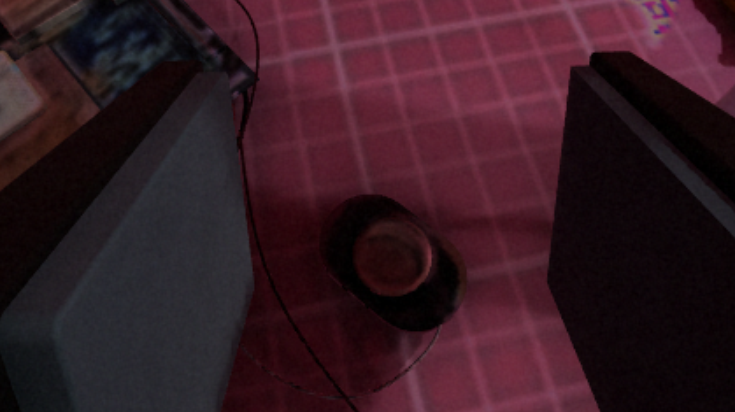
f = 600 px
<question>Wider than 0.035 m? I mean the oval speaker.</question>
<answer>no</answer>
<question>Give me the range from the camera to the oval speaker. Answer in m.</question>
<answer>Roughly 0.09 m.</answer>
